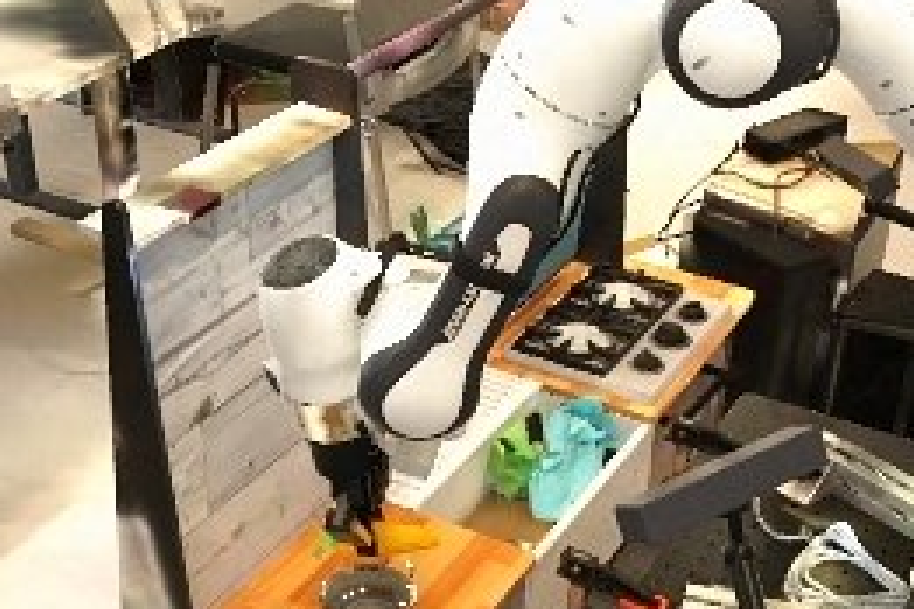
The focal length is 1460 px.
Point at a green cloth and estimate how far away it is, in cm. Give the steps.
Position in the image: (520, 439)
Opposite edges: (500, 489), (538, 406)
Span in pixels = √((538 − 500)² + (489 − 406)²) = 91 px
Physical span ≈ 12.0 cm
Distance from the camera = focal length × physical span / span in pixels = 1460 × 12.0 / 91 = 192.5 cm
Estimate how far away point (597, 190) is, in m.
2.155
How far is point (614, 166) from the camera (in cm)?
212.2
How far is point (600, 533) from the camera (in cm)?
181.5
